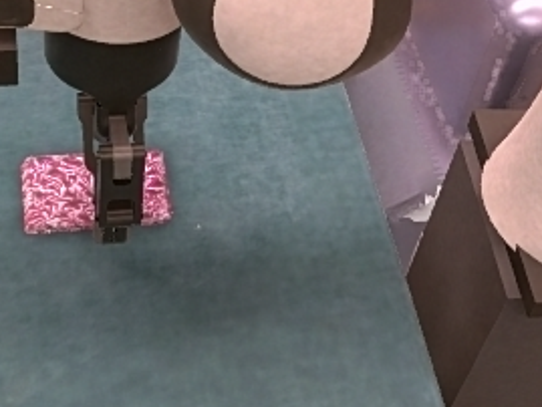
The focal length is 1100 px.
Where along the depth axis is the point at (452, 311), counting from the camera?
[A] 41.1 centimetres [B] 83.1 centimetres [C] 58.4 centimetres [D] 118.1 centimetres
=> B
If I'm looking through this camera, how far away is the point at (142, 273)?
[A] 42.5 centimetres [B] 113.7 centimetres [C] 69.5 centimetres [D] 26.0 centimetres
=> C
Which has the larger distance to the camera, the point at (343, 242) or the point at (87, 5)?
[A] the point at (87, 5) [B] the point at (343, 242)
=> B
